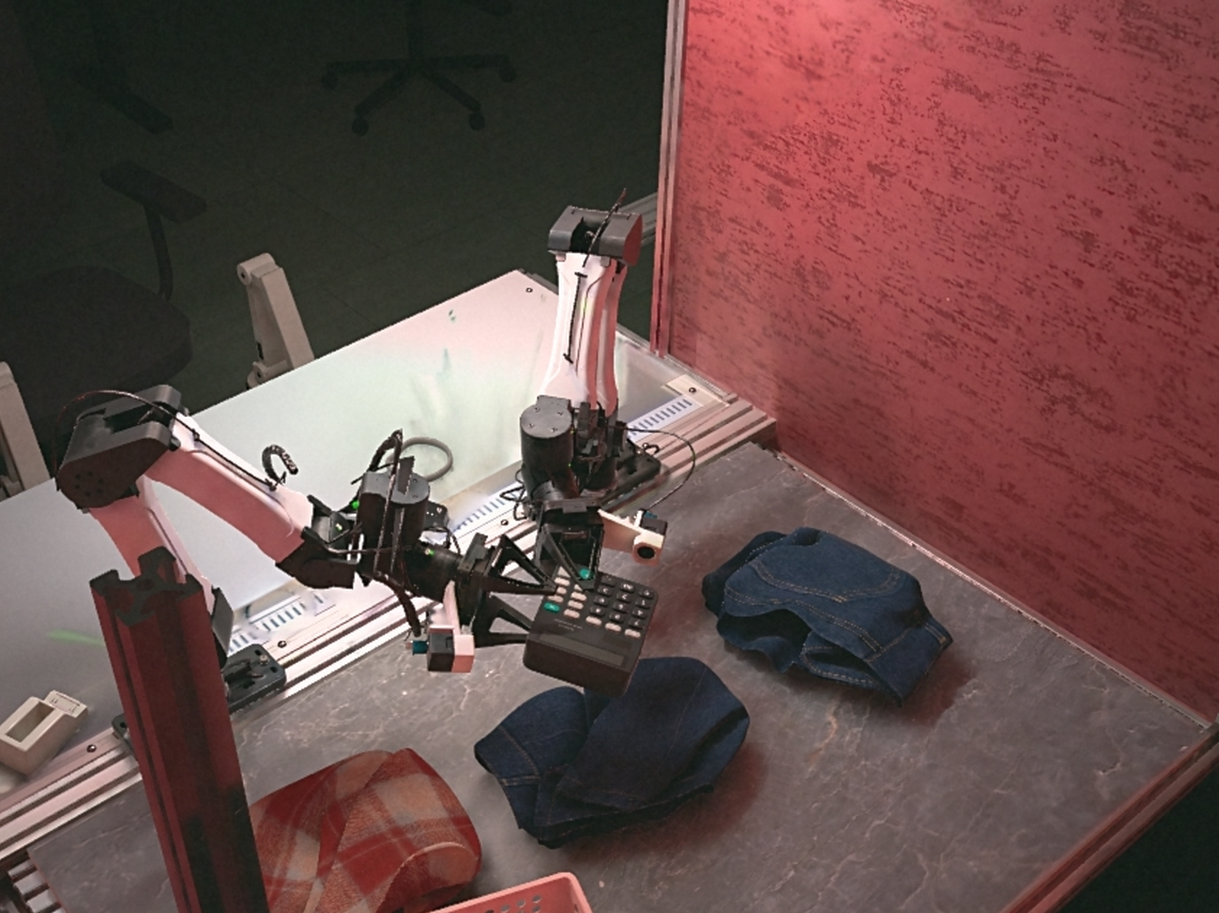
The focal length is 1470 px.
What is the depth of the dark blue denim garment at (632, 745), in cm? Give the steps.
True size ≈ 29.0 cm
Endpoints: (502, 789), (745, 707)
Size in pixels = √((745 - 502)² + (789 - 707)²) = 256 px
Distance from the camera = focal length × true size / size in pixels = 1470 × 29.0 / 256 = 166.5 cm
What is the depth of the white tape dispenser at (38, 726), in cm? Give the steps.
True size ≈ 10.4 cm
Endpoints: (3, 762), (69, 696)
Size in pixels = √((69 - 3)² + (762 - 696)²) = 93 px
Distance from the camera = focal length × true size / size in pixels = 1470 × 10.4 / 93 = 164.4 cm
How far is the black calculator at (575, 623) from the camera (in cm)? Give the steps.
True size ≈ 11.5 cm
Endpoints: (537, 611), (642, 646)
Size in pixels = √((642 - 537)² + (646 - 611)²) = 111 px
Distance from the camera = focal length × true size / size in pixels = 1470 × 11.5 / 111 = 152.3 cm
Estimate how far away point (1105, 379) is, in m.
1.634
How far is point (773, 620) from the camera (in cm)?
179.4
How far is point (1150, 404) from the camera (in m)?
1.601
